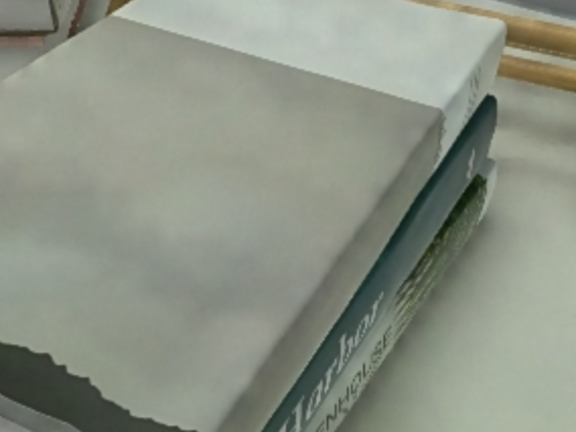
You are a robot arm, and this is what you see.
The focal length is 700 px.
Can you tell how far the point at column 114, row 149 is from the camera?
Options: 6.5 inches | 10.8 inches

10.8 inches

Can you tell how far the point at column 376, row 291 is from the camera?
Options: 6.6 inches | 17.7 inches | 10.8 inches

10.8 inches

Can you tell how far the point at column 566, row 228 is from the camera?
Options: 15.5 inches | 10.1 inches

15.5 inches

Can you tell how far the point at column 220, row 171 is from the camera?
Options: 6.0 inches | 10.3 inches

10.3 inches

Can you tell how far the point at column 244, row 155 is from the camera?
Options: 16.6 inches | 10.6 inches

10.6 inches

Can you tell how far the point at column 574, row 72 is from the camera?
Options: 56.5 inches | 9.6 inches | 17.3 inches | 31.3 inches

17.3 inches

